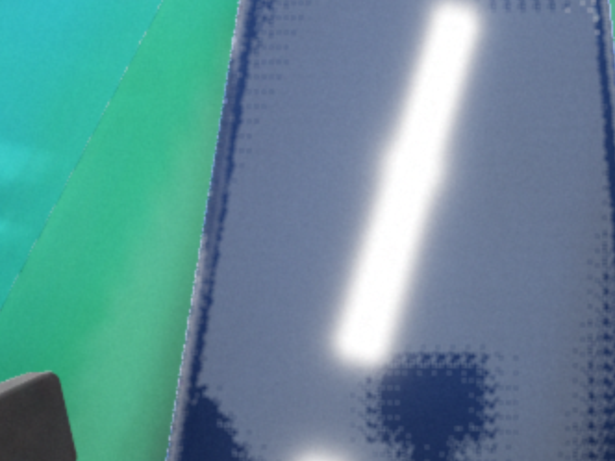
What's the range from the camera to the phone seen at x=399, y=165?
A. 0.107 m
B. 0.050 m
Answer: A
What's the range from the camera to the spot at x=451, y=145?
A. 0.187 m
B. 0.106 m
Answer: B
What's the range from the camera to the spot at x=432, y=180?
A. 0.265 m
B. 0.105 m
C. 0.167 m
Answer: B
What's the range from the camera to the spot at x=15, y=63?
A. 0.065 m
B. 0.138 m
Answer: B
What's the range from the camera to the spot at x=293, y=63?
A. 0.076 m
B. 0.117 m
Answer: B
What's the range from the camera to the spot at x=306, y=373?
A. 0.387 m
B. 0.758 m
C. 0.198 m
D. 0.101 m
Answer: D
